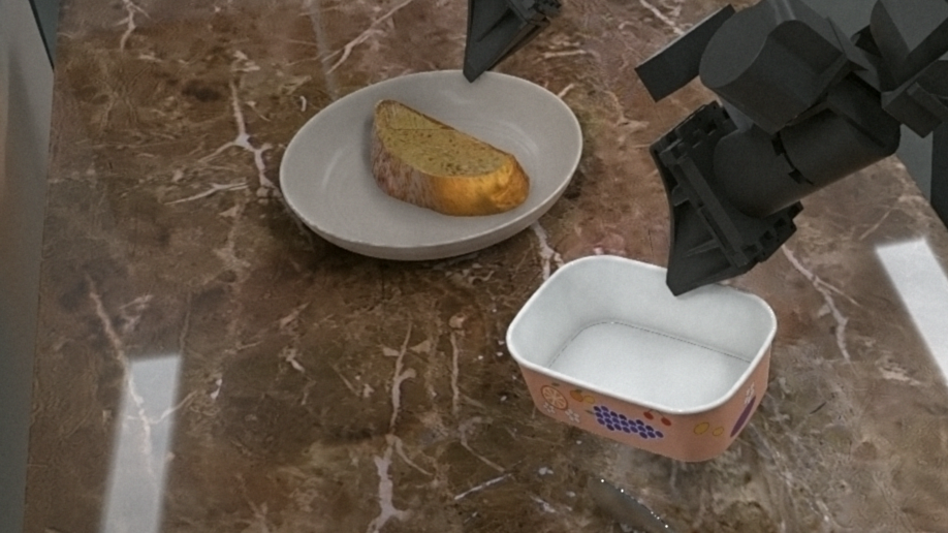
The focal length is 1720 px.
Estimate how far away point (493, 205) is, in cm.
138.6
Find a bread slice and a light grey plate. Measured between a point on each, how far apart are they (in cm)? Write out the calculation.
Bread slice: at (418, 153), depth ≈ 141.6 cm
Light grey plate: at (350, 214), depth ≈ 141.0 cm
Difference across the image ≈ 7.5 cm
Depth difference = 141.6 − 141.0 = 0.6 cm
Straight-line distance = √(difference across the image² + depth difference²) = √(7.5² + 0.6²) = 7.5 cm
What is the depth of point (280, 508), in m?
1.153
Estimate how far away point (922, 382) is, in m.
1.190
